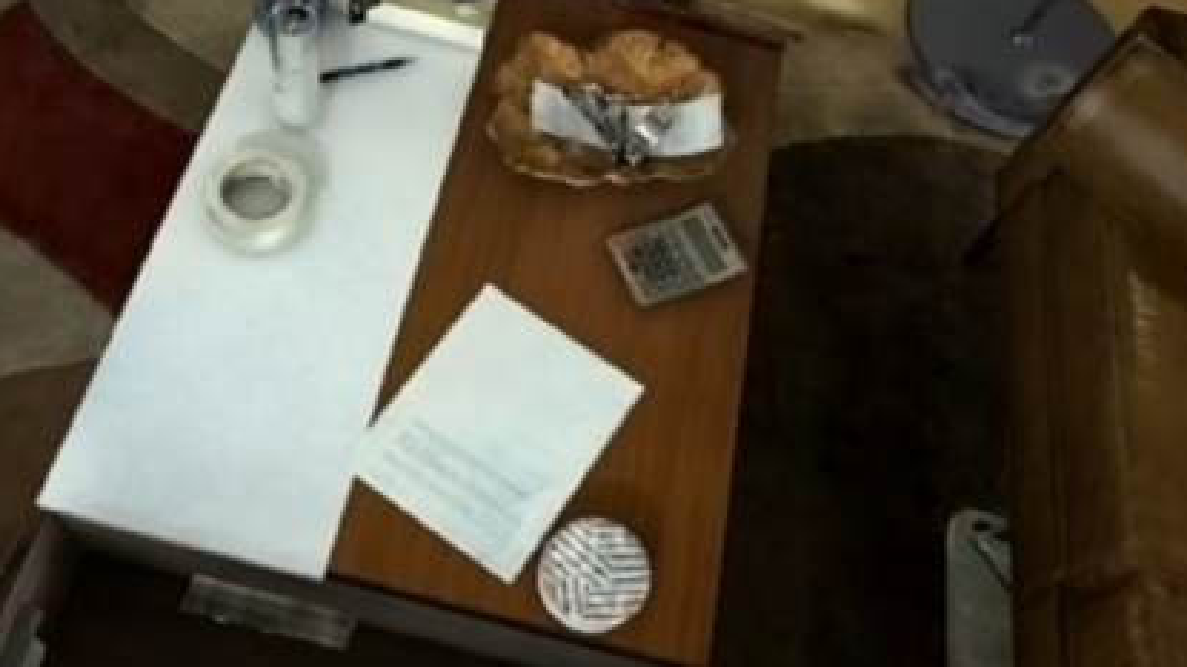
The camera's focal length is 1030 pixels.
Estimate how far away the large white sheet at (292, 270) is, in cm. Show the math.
Physical span ~ 29.8 cm
Edges: (166, 213), (400, 319)
Apparent span = sqrt((400 - 166)**2 + (319 - 213)**2) = 257 px
Distance = focal length * physical span / apparent span = 1030 * 29.8 / 257 = 119.4 cm
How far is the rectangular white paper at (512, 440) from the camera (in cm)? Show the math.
Physical span ~ 21.5 cm
Edges: (415, 372), (577, 486)
Apparent span = sqrt((577 - 415)**2 + (486 - 372)**2) = 198 px
Distance = focal length * physical span / apparent span = 1030 * 21.5 / 198 = 111.8 cm
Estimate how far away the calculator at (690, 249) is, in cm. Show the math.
Physical span ~ 14.2 cm
Edges: (623, 272), (731, 236)
Apparent span = sqrt((731 - 623)**2 + (272 - 236)**2) = 114 px
Distance = focal length * physical span / apparent span = 1030 * 14.2 / 114 = 128.3 cm
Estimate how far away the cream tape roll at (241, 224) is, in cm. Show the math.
Physical span ~ 11.4 cm
Edges: (205, 198), (308, 198)
Apparent span = 308 - 205 = 103 px
Distance = focal length * physical span / apparent span = 1030 * 11.4 / 103 = 114.0 cm
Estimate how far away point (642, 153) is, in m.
1.292
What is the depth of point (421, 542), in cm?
105.1
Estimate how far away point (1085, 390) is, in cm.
130.9
